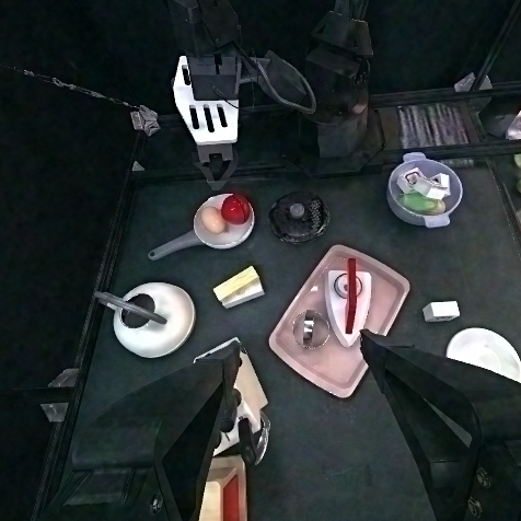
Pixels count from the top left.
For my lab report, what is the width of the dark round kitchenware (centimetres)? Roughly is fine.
Probably around 12 centimeters.
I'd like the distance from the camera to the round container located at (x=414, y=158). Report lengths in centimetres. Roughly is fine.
It's 48 centimeters away.
